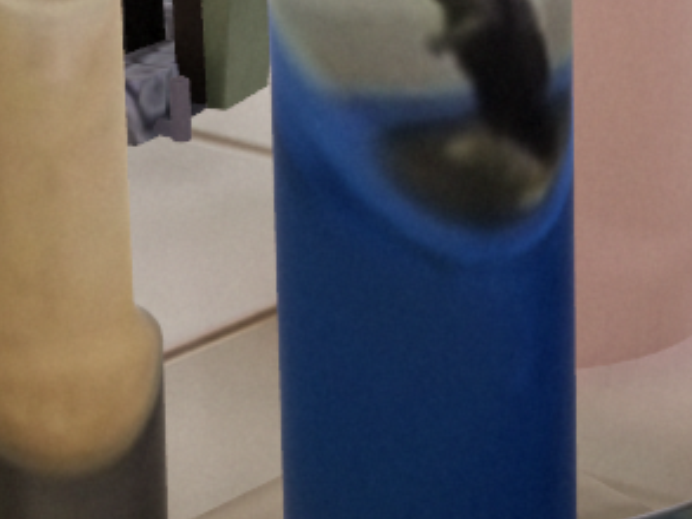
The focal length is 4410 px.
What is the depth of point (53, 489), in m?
0.649
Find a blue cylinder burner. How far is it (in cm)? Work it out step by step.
Location: (397, 182)
Edge pixels: (274, 175), (573, 166)
Size in the image = sqrt((573 - 274)^2 + (175 - 166)^2) = 299 px
True size: about 4.9 cm
Distance = focal length * true size / size in the image = 4410 * 4.9 / 299 = 72.3 cm
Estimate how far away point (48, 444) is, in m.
0.647
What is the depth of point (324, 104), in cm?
70.8
